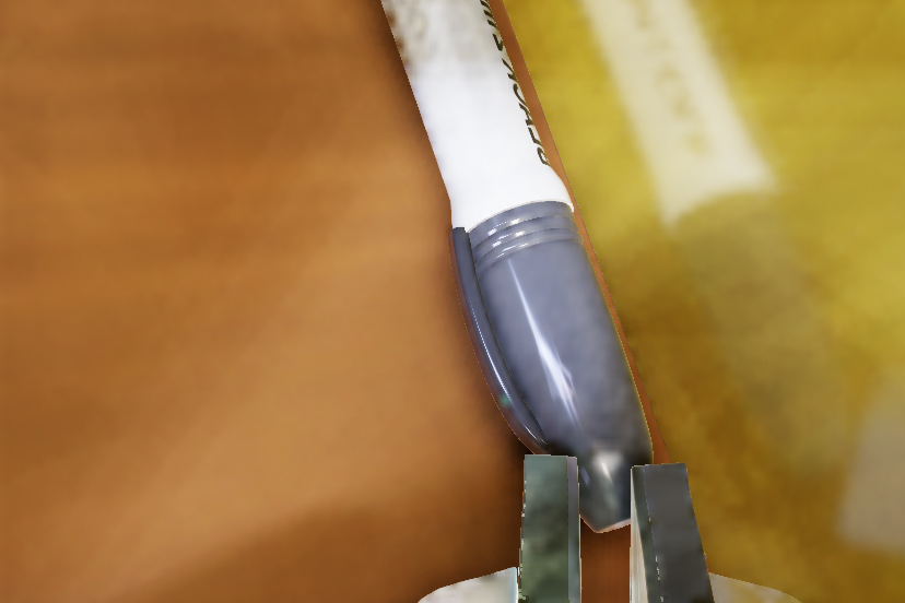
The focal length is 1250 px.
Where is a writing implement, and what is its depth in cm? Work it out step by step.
Pixel: (484, 125)
Edge pixels: (407, 75), (503, 44)
Apparent span = √((503 - 407)² + (75 - 44)²) = 101 px
Actual span ≈ 1.6 cm
Distance = focal length · actual span / apparent span = 1250 · 1.6 / 101 = 19.8 cm
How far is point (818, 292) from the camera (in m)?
0.170
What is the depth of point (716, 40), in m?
0.182
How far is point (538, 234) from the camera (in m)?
0.183
